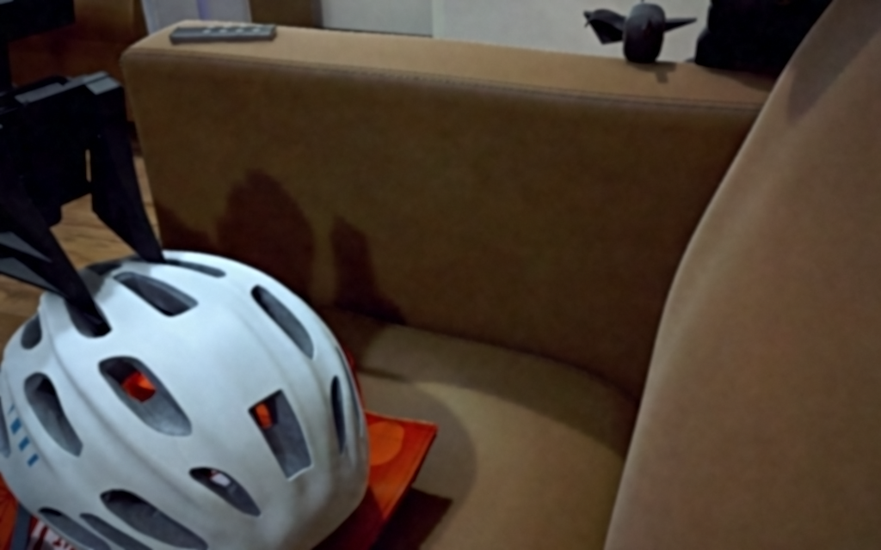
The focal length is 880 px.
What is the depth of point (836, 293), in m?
0.313
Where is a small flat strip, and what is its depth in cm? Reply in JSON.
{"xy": [192, 37], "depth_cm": 78.5}
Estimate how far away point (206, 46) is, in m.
0.778
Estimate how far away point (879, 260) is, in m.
0.298
